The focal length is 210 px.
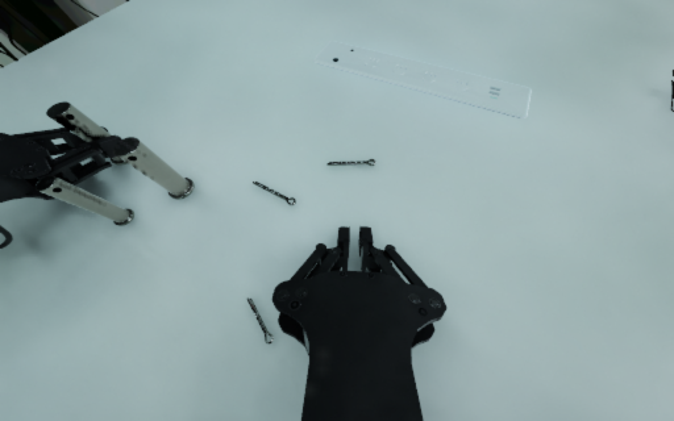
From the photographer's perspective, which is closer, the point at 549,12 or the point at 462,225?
the point at 462,225

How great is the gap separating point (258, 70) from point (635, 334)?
474mm

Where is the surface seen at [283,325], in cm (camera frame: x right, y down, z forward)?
(-3.0, 6.6, 12.0)

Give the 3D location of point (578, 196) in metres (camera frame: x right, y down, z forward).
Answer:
(0.235, -0.013, 0.205)

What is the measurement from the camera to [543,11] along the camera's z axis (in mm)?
359

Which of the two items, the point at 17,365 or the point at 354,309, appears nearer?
the point at 354,309

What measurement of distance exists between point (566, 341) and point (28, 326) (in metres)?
0.42

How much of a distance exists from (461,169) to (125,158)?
302 mm

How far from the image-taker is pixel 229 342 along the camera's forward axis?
161mm

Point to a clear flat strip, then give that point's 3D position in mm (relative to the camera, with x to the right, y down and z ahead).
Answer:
(477, 86), at (183, -162, 275)

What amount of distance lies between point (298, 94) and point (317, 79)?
39 mm

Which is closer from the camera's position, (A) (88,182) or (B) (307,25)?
(A) (88,182)

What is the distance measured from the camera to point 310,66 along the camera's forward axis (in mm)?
312

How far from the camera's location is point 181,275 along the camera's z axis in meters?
0.18

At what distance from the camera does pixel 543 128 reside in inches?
9.64

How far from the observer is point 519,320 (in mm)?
161

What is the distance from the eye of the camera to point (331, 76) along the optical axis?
0.30 metres

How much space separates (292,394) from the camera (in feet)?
0.48
